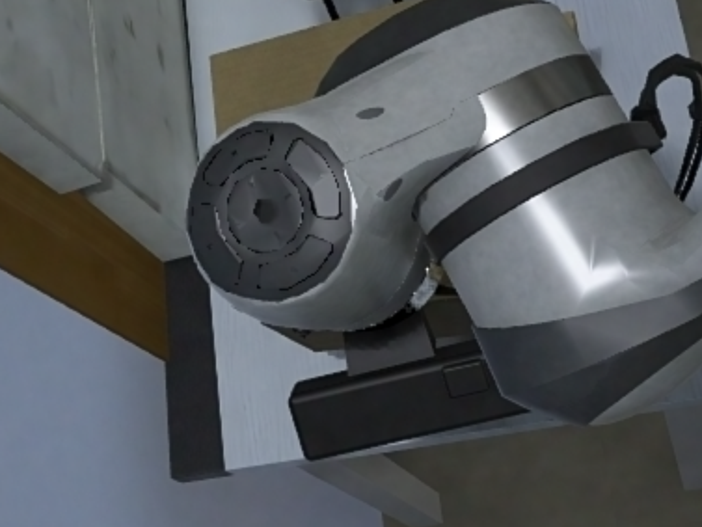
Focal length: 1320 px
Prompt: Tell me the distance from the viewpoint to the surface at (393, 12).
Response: 86.2 cm

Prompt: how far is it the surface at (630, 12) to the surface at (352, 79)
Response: 63.3 cm

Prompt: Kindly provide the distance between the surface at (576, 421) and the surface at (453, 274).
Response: 7.4 cm

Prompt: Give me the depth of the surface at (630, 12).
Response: 110.0 cm

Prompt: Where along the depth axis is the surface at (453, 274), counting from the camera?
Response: 53.2 cm

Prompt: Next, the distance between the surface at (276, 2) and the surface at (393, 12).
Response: 35.0 cm

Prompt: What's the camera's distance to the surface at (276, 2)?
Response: 119.1 cm

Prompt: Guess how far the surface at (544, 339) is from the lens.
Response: 49.8 cm

